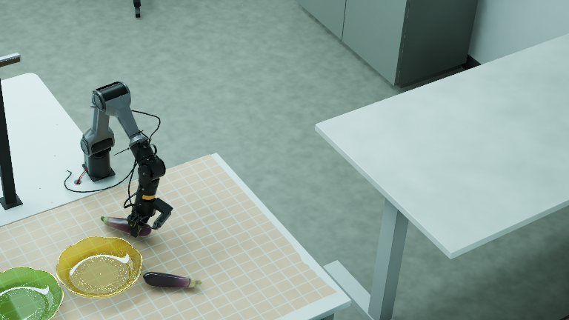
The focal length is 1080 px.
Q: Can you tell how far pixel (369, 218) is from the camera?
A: about 452 cm
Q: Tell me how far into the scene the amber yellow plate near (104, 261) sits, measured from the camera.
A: about 319 cm
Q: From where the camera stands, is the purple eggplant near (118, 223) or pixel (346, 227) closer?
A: the purple eggplant near (118, 223)
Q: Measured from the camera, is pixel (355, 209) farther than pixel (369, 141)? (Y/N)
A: Y
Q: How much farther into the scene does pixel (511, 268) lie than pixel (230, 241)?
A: about 105 cm
